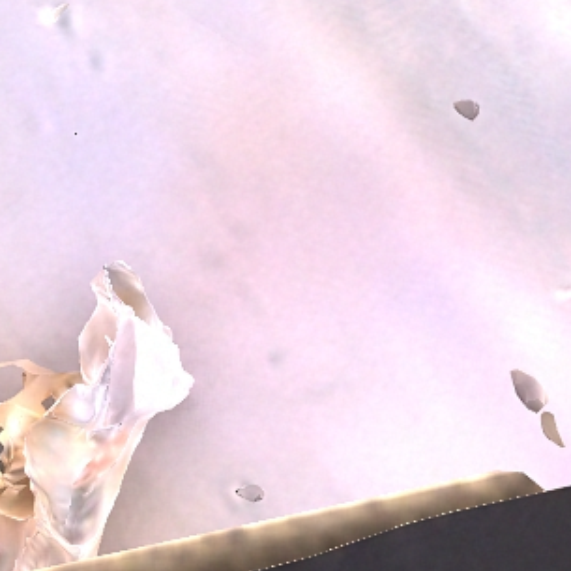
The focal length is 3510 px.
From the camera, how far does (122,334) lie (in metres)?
0.519

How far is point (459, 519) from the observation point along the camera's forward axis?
0.684ft

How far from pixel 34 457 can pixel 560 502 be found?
0.315m

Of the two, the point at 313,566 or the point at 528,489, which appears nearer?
the point at 313,566

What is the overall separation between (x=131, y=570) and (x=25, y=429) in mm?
339

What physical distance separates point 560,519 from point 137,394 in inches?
12.04

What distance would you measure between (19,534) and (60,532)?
0.023 meters

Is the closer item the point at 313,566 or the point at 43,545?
the point at 313,566

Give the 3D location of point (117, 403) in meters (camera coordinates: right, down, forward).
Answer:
(-0.025, 0.017, 0.517)

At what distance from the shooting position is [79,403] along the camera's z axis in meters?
0.516

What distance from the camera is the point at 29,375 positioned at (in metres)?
0.572

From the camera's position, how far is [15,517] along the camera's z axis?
54.7 centimetres

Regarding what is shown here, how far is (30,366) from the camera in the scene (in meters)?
0.575

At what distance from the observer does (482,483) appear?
234 mm

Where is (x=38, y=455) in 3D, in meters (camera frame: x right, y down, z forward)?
(-0.037, 0.025, 0.519)

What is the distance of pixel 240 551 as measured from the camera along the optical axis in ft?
0.746
